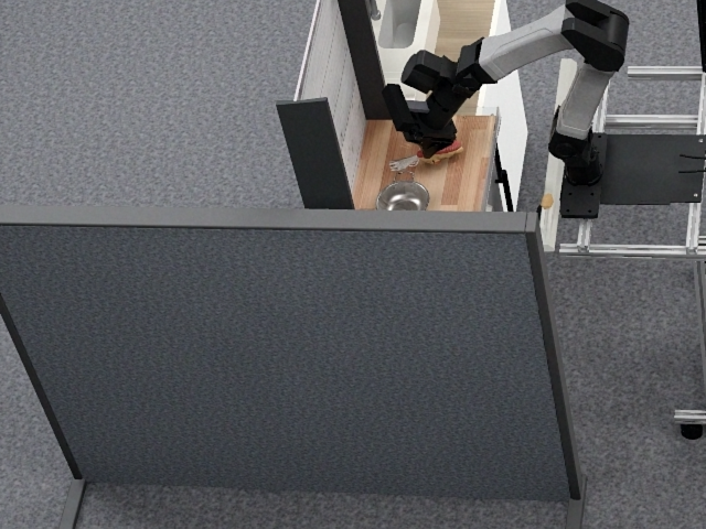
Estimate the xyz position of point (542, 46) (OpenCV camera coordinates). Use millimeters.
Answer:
(324, -373, 4190)

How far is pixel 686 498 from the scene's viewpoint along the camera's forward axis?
4.725 metres

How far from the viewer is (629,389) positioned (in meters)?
4.911

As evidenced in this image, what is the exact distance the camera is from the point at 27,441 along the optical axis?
5.082 metres

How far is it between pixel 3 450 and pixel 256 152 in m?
0.914

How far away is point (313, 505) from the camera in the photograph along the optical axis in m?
4.860

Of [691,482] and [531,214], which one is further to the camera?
[691,482]

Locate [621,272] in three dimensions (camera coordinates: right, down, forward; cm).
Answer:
(56.0, 1.7, 510.2)

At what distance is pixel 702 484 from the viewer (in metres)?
4.740

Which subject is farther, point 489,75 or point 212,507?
point 212,507

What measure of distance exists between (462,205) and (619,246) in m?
0.304

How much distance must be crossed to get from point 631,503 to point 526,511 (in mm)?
204

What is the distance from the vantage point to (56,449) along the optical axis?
16.588 feet

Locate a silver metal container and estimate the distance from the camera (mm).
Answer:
(393, 200), 4524 mm

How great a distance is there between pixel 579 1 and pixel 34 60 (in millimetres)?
2002

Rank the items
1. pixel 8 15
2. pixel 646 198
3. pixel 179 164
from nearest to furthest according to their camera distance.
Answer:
1. pixel 646 198
2. pixel 179 164
3. pixel 8 15

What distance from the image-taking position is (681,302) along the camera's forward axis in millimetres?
5027

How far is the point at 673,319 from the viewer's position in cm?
500.4
